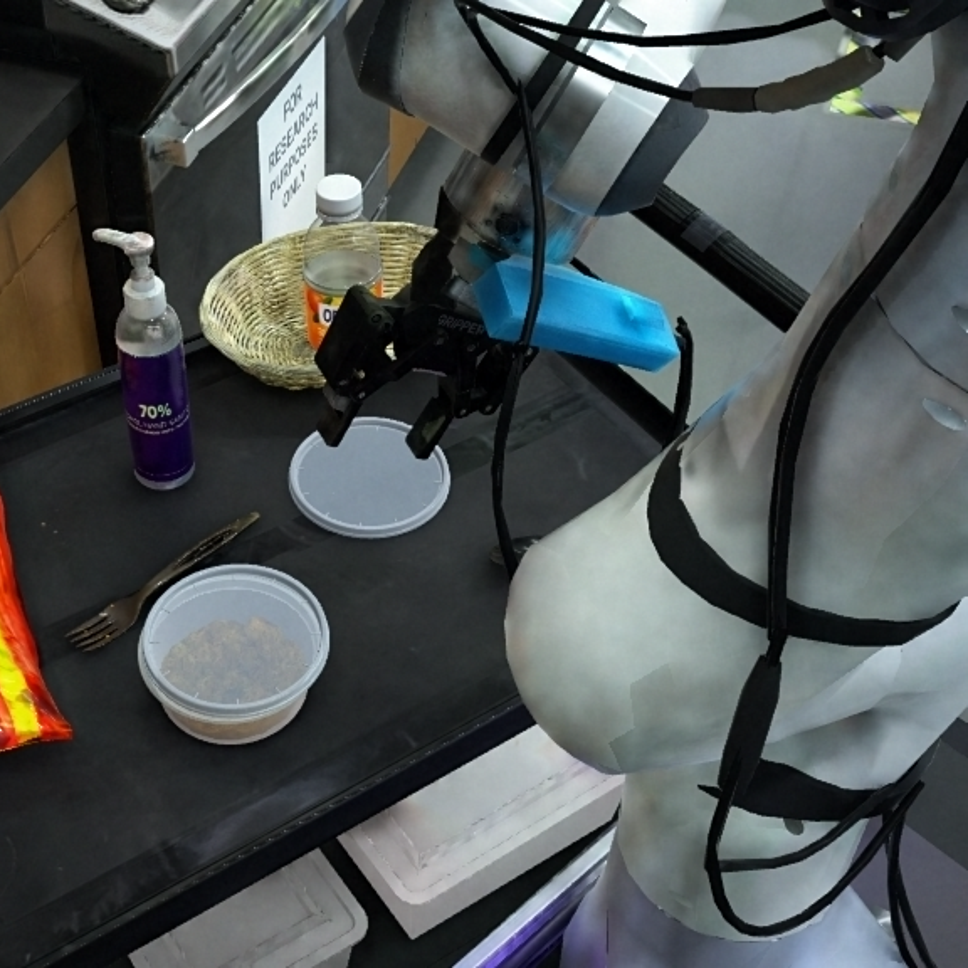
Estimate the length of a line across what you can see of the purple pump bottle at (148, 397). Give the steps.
Actual size ≈ 4.4 cm
Edges: (124, 400), (187, 393)
Size in pixels = √((187 − 124)² + (400 − 393)²) = 63 px
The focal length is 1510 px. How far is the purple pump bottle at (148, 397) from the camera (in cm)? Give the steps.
Depth = focal length × actual size / size in pixels = 1510 × 4.4 / 63 = 105.5 cm
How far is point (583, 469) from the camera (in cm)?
113.0
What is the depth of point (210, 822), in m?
0.92
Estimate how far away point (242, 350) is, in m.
1.21
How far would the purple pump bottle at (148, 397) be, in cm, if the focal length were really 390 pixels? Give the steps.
Depth = focal length × actual size / size in pixels = 390 × 4.4 / 63 = 27.2 cm
